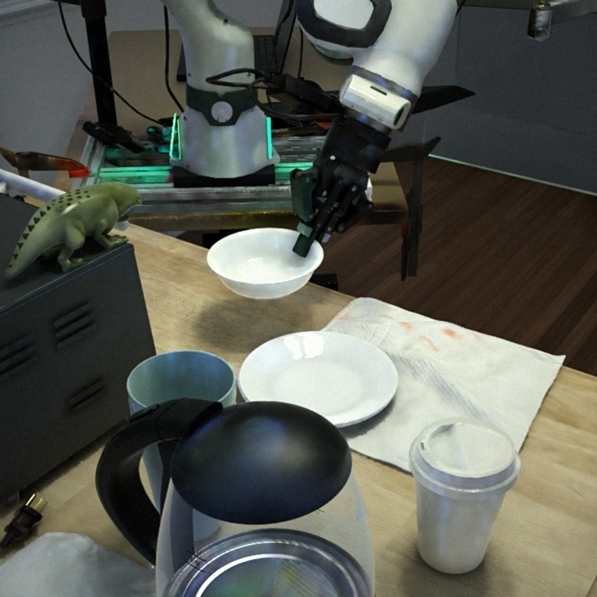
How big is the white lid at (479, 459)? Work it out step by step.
True size ≈ 9.1 cm
Edge pixels: (408, 459), (520, 459)
Size in pixels = 520 - 408 = 112 px
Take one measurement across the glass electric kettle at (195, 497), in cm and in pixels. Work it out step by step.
True size ≈ 20.4 cm
Edge pixels: (98, 497), (363, 497)
Size in pixels = 363 - 98 = 265 px
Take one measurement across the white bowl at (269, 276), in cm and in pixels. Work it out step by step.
True size ≈ 13.1 cm
Edge pixels: (207, 263), (320, 263)
Size in pixels = 320 - 207 = 113 px
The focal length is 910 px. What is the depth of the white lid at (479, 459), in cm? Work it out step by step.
Distance from the camera = focal length * true size / size in pixels = 910 * 9.1 / 112 = 73.9 cm
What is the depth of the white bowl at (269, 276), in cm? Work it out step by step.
Distance from the camera = focal length * true size / size in pixels = 910 * 13.1 / 113 = 105.5 cm
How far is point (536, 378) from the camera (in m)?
1.02
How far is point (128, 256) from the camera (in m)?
0.87
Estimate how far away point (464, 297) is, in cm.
295.4
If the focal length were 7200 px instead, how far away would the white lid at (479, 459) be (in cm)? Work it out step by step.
Distance from the camera = focal length * true size / size in pixels = 7200 * 9.1 / 112 = 585.0 cm
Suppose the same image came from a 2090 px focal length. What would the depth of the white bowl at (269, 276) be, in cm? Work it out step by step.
Distance from the camera = focal length * true size / size in pixels = 2090 * 13.1 / 113 = 242.3 cm
